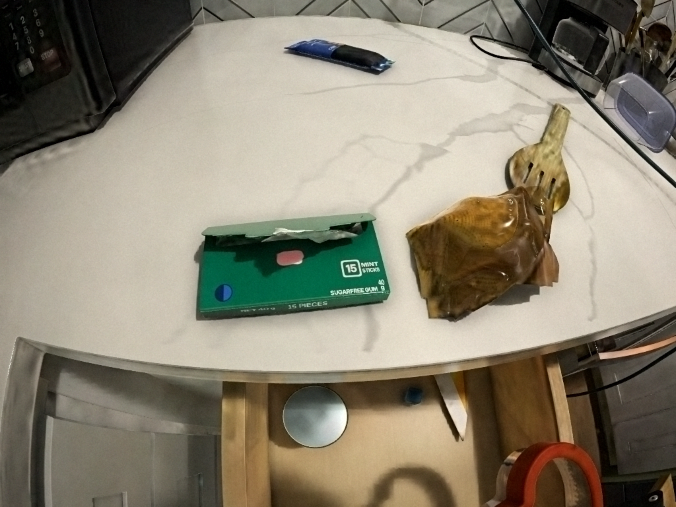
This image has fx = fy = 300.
The length of the green box is what?
A. 8.9cm
B. 24.3cm
C. 14.7cm
A
Based on this photo, what's the distance between the clear container near (645, 105) and the heart shaped biscuit cutter near (525, 470)?
A. 115.7cm
B. 57.8cm
B
Please report the distance between the lens and the green box.
A. 7.7cm
B. 24.7cm
C. 13.8cm
C
Which one's further back, the heart shaped biscuit cutter or the clear container near (645, 105)?
A. the heart shaped biscuit cutter
B. the clear container
B
